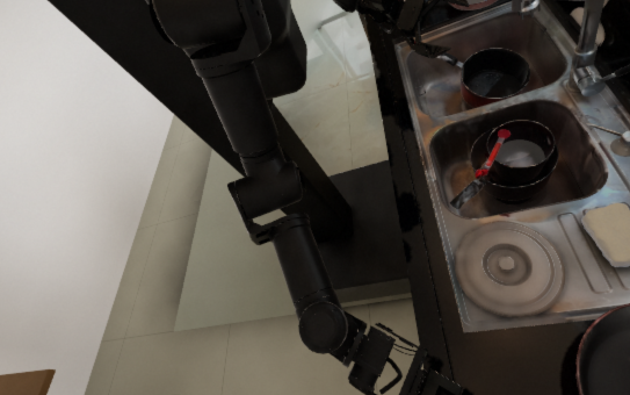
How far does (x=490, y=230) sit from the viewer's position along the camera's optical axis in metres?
0.680

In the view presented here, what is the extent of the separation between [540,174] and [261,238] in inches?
28.01

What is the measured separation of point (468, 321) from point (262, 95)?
21.85 inches

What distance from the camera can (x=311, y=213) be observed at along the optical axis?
4.199 ft

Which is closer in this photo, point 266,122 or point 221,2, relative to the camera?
point 221,2

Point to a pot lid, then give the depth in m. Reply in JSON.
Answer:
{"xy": [501, 263], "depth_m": 0.631}

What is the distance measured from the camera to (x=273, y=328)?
177.1cm

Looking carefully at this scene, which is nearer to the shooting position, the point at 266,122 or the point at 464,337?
the point at 266,122

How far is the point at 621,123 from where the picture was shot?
671 millimetres

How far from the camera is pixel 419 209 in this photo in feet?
2.469

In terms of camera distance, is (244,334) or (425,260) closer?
(425,260)

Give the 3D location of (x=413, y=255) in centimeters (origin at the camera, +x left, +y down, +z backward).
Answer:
(-20.7, 11.9, -69.2)

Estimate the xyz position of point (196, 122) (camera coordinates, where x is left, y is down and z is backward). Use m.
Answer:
(0.304, -0.194, -0.868)

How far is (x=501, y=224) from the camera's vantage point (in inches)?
26.67

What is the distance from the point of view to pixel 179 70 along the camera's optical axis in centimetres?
73.2

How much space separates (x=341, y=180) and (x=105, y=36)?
44.77 inches

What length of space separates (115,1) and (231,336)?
1.668 m

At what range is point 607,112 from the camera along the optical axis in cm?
69.5
